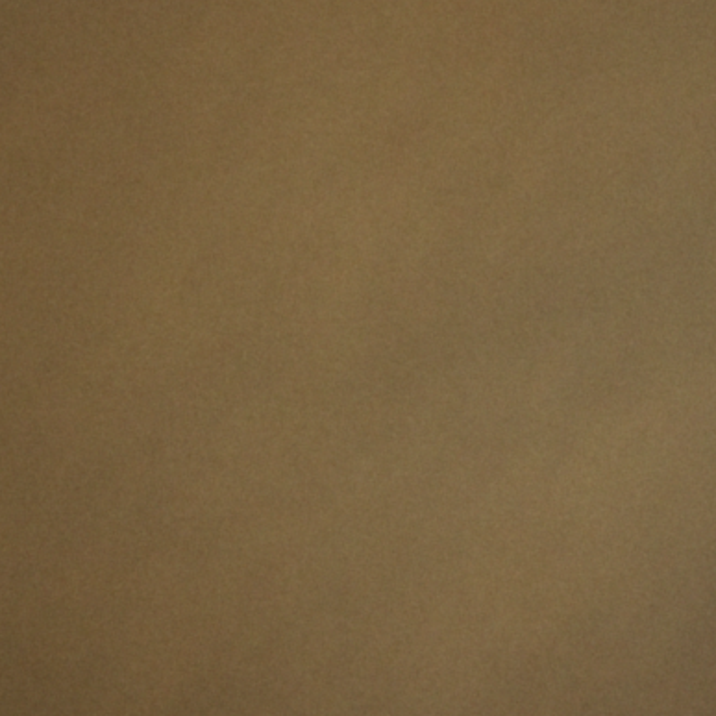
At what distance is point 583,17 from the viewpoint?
4.468 ft

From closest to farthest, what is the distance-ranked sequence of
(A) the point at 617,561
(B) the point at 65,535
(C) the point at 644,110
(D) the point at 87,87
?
(D) the point at 87,87, (B) the point at 65,535, (C) the point at 644,110, (A) the point at 617,561

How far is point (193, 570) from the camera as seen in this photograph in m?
1.38

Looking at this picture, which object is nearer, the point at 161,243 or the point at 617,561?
the point at 161,243

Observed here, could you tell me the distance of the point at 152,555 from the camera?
1.36 metres

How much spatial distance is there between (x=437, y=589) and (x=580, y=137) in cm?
18.6

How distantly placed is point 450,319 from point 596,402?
0.11 meters

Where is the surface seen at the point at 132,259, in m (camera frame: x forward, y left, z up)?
(1.269, 0.068, 0.030)

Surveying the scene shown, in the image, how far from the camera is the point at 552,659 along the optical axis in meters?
1.57

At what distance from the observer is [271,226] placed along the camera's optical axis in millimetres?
1308

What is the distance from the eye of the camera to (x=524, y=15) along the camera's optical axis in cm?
133.9

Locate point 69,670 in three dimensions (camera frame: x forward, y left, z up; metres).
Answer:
(1.363, 0.093, -0.101)

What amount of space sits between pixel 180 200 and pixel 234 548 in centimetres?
16.4

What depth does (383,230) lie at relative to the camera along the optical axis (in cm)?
135.0

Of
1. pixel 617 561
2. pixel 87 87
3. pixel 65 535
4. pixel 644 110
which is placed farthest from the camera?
pixel 617 561

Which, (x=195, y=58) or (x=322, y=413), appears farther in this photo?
(x=322, y=413)

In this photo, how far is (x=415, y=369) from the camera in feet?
4.61

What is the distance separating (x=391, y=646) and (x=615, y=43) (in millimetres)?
243

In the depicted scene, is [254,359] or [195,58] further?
[254,359]

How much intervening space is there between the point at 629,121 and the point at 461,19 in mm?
115

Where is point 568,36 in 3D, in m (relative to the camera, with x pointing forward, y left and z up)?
(1.362, -0.068, 0.104)

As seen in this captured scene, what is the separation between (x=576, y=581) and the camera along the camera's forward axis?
1.55 m

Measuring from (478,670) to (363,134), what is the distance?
29.4cm
